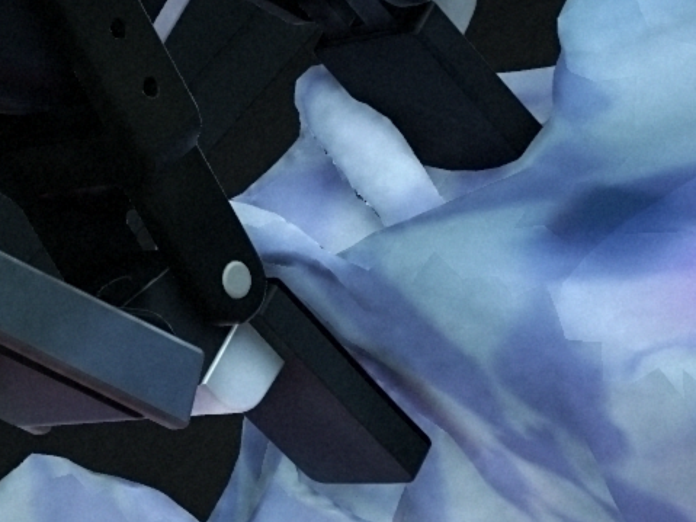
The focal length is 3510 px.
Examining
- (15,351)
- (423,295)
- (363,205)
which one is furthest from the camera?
(363,205)

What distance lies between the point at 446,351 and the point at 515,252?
23 mm

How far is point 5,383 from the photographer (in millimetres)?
453

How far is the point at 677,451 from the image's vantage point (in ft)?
1.462

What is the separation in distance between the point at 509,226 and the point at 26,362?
0.069 meters

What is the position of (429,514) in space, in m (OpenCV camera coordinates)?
(0.012, 0.038, 0.526)

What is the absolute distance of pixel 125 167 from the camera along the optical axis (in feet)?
1.501

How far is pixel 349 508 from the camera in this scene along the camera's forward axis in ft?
1.713

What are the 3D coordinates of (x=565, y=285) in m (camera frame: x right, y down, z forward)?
(0.028, 0.003, 0.450)

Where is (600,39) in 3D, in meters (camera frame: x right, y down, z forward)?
(0.036, -0.031, 0.497)

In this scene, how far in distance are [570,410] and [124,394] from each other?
0.191 feet

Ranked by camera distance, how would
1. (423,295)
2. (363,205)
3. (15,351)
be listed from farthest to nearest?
(363,205)
(423,295)
(15,351)

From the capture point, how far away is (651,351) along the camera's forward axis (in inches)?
17.29

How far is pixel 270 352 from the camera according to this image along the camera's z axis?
0.479 metres

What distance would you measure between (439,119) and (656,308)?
7.8cm

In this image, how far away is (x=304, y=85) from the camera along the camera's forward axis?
52.5 centimetres

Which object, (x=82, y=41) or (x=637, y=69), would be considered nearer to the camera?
(x=82, y=41)

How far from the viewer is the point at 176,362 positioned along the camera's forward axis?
456 millimetres

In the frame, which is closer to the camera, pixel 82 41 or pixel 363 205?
pixel 82 41

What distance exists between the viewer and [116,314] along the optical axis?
0.450m

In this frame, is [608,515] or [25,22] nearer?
[25,22]

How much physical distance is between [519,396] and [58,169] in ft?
0.224

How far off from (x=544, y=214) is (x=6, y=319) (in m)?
0.076
